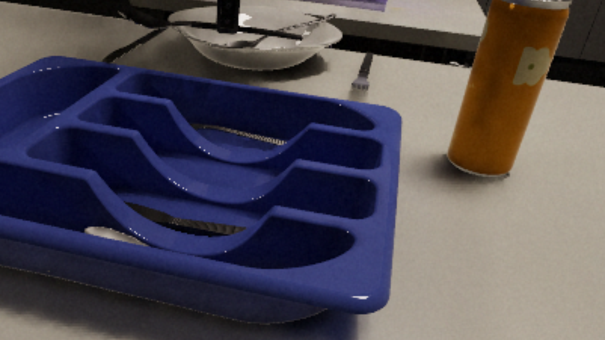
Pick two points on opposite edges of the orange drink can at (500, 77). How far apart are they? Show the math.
Physical span: about 5.6 cm
Edges: (472, 68), (539, 91)
Span in pixels = sqrt((539 - 472)^2 + (91 - 68)^2) = 71 px
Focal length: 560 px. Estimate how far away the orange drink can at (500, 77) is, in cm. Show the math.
Depth = focal length * physical span / span in pixels = 560 * 5.6 / 71 = 44.2 cm
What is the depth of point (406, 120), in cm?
59.2
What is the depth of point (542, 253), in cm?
39.7
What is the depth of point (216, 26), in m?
0.548
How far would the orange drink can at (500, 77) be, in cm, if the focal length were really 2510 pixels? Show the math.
Depth = focal length * physical span / span in pixels = 2510 * 5.6 / 71 = 198.0 cm
